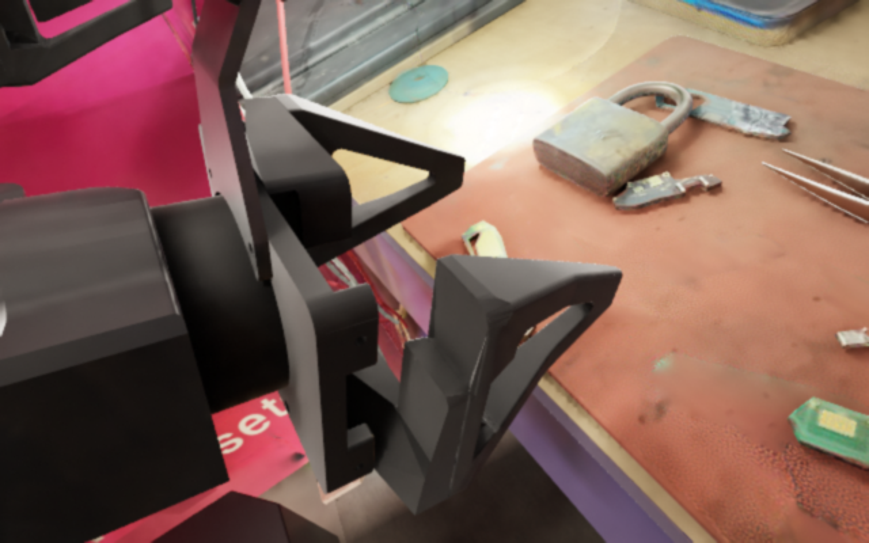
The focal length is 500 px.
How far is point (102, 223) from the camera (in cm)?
10.3
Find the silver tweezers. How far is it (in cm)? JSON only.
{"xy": [842, 202], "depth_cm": 18.3}
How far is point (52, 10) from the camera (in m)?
0.308
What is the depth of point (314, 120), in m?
0.171
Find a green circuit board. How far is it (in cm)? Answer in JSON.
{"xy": [847, 441], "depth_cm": 13.9}
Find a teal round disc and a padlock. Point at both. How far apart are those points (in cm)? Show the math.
Teal round disc: pixel (418, 83), depth ≈ 33.5 cm
Padlock: pixel (617, 143), depth ≈ 21.7 cm
Offset across the image ≈ 11.4 cm
Depth offset = 33.5 − 21.7 = 11.8 cm
Distance = √(offset across the image² + depth offset²) = √(11.4² + 11.8²) = 16.4 cm
